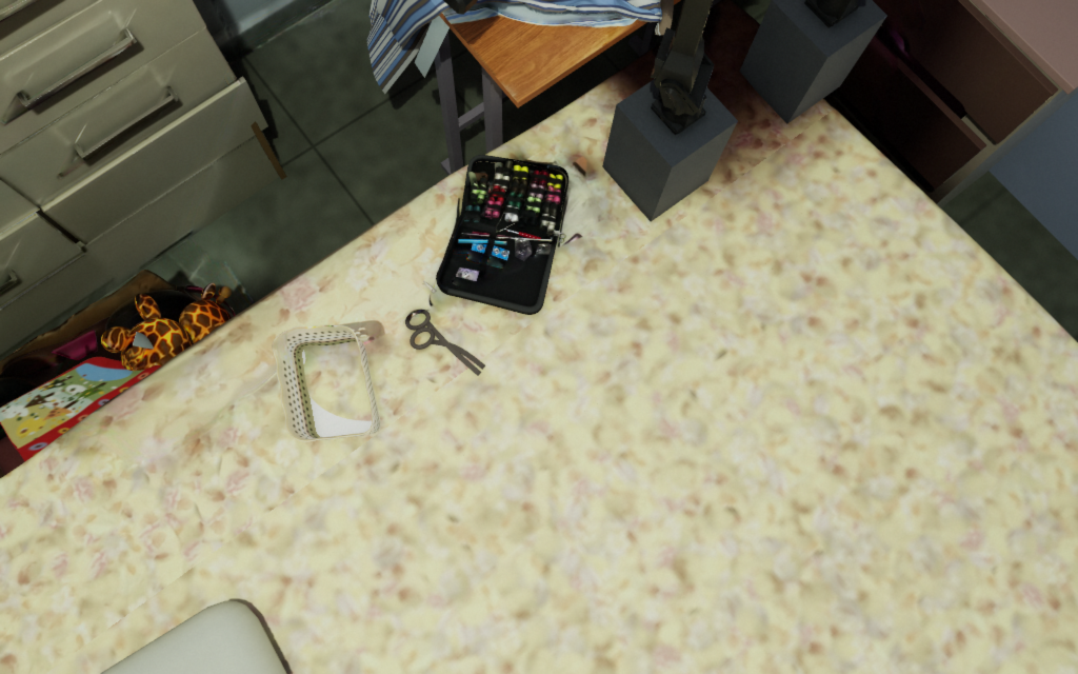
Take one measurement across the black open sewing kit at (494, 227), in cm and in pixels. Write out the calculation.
Real span ≈ 17.5 cm
Opposite edges: (459, 217), (555, 245)
Apparent span = √((555 − 459)² + (245 − 217)²) = 100 px
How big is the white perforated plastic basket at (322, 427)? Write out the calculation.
Real span ≈ 18.5 cm
Opposite edges: (316, 325), (335, 439)
Apparent span = √((335 − 316)² + (439 − 325)²) = 116 px
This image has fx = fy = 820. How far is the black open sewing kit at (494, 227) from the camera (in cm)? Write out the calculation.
Distance from the camera = focal length × real span / apparent span = 820 × 17.5 / 100 = 143.5 cm
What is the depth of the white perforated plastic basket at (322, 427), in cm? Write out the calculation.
Distance from the camera = focal length × real span / apparent span = 820 × 18.5 / 116 = 130.8 cm
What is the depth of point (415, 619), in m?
1.251
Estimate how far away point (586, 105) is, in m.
1.567
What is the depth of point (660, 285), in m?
1.444
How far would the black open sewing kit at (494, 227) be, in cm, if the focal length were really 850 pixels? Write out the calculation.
Distance from the camera = focal length × real span / apparent span = 850 × 17.5 / 100 = 148.8 cm
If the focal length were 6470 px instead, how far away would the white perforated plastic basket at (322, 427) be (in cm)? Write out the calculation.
Distance from the camera = focal length × real span / apparent span = 6470 × 18.5 / 116 = 1031.9 cm
